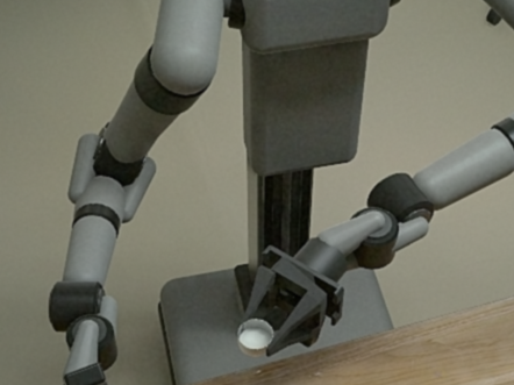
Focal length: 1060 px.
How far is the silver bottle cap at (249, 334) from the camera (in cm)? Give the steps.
Real size ≈ 3.8 cm
Endpoints: (238, 329), (269, 344)
Size in pixels = sqrt((269 - 238)^2 + (344 - 329)^2) = 34 px
Distance = focal length * real size / size in pixels = 1060 * 3.8 / 34 = 118.5 cm
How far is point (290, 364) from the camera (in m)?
1.391
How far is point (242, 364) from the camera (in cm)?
216.7
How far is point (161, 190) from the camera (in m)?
2.701
